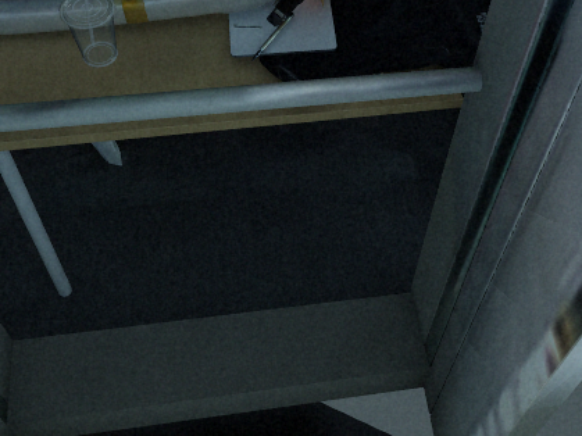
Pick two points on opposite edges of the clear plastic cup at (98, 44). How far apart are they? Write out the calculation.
Actual size ≈ 6.9 cm
Edges: (78, 48), (116, 41)
Size in the image = √((116 − 78)² + (48 − 41)²) = 39 px
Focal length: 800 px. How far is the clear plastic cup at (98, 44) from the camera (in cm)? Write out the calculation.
Distance from the camera = focal length × actual size ÷ size in the image = 800 × 6.9 ÷ 39 = 141.5 cm
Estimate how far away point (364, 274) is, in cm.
206.4
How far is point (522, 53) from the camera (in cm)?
111.0
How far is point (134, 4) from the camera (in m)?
1.497
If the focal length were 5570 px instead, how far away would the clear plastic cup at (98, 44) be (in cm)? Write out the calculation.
Distance from the camera = focal length × actual size ÷ size in the image = 5570 × 6.9 ÷ 39 = 985.5 cm
